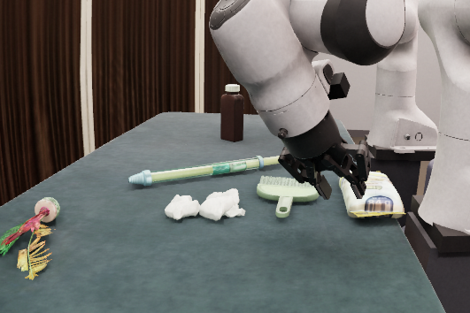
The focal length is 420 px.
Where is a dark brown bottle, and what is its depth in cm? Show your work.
Pixel: (228, 123)
Edge pixels: (232, 91), (232, 141)
Span in the image = 141 − 91 = 50 px
Actual span ≈ 14.0 cm
Depth = focal length × actual span / span in the image = 420 × 14.0 / 50 = 117.6 cm
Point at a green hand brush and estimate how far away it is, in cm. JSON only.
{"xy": [308, 194], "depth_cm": 74.3}
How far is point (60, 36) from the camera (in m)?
1.463
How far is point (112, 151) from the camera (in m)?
1.053
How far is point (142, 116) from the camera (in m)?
1.760
